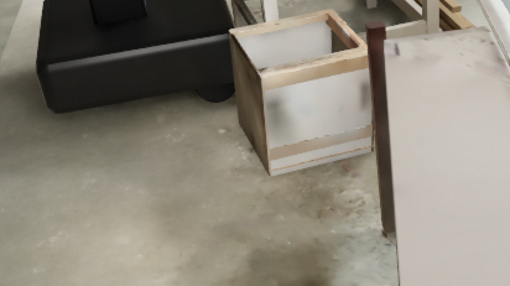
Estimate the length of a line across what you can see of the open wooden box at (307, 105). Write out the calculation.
Physical size ≈ 42.7 cm
Edge pixels: (289, 17), (319, 164)
Size in pixels = √((319 - 289)² + (164 - 17)²) = 150 px
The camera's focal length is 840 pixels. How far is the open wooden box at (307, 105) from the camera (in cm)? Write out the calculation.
Depth = focal length · physical size / size in pixels = 840 · 42.7 / 150 = 239.1 cm
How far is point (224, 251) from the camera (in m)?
2.056
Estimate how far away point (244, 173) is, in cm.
232.2
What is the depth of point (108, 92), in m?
2.458
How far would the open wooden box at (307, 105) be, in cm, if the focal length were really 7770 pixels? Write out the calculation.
Depth = focal length · physical size / size in pixels = 7770 · 42.7 / 150 = 2211.9 cm
